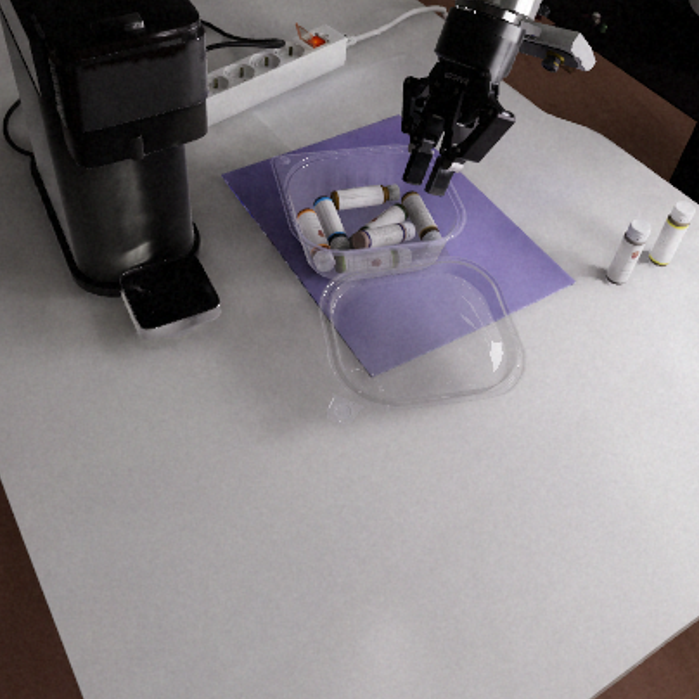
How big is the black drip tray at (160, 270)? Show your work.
Actual size: about 7.7 cm
Opposite edges: (131, 304), (205, 279)
Size in pixels = sqrt((205 - 131)^2 + (304 - 279)^2) = 78 px
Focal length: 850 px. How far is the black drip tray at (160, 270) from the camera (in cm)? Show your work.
Depth = focal length * actual size / size in pixels = 850 * 7.7 / 78 = 83.9 cm
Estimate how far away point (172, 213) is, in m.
0.84
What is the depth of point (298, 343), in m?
0.84
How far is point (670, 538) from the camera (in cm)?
70.5
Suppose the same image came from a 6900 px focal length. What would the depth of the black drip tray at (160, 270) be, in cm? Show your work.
Depth = focal length * actual size / size in pixels = 6900 * 7.7 / 78 = 681.2 cm
